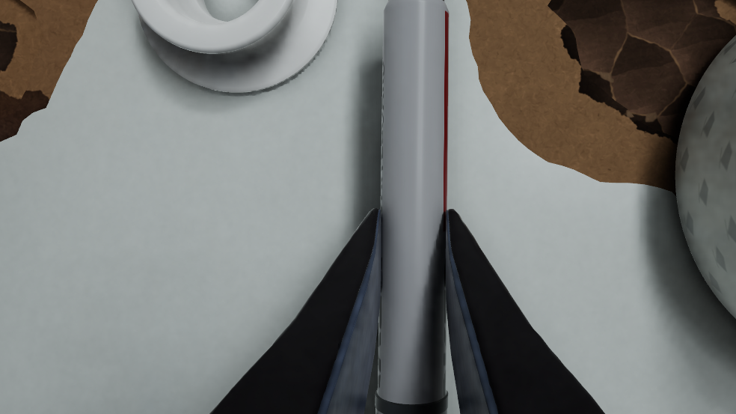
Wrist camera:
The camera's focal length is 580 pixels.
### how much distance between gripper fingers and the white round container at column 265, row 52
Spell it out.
seven centimetres

